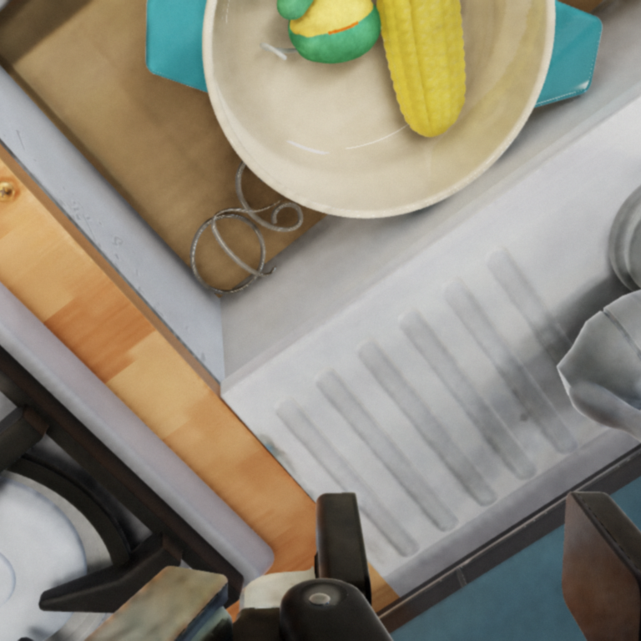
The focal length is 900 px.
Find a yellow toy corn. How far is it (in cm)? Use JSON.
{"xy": [419, 88], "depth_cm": 34.9}
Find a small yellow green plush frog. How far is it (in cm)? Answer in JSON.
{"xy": [339, 27], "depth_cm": 33.3}
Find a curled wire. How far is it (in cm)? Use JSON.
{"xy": [269, 225], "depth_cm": 39.0}
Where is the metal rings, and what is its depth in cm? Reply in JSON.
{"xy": [224, 291], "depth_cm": 40.2}
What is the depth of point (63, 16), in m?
0.34
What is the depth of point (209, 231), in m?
0.39
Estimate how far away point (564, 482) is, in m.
0.35
